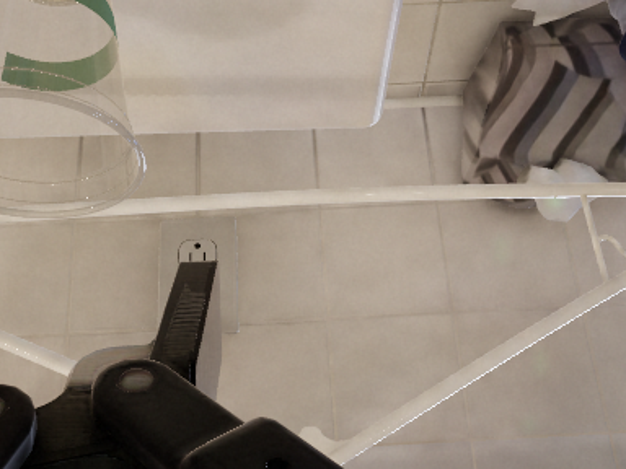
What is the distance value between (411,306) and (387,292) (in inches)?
0.98

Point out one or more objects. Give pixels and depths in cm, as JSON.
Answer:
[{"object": "white coat hanger", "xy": [207, 202], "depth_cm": 42.6}, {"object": "clear cup", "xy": [43, 88], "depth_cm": 30.5}]

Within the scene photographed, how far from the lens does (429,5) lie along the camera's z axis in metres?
0.728

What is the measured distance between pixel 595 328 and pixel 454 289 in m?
0.124

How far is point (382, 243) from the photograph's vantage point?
0.775 metres

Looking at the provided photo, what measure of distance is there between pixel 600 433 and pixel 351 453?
0.394 meters

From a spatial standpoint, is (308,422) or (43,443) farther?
(308,422)

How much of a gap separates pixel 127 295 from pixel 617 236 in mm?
442

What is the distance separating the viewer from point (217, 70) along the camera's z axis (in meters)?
0.467

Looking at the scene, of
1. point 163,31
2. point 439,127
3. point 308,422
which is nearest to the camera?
point 163,31

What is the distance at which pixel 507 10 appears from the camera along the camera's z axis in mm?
739

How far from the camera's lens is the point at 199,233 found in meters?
0.774

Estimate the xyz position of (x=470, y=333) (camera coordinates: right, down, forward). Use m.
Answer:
(0.135, 0.085, 0.736)

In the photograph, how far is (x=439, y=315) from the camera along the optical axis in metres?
0.743

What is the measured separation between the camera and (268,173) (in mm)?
808

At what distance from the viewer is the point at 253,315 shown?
0.742 meters

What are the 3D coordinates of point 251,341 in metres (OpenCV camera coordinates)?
(-0.052, 0.091, 0.732)

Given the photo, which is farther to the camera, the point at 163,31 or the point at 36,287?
the point at 36,287
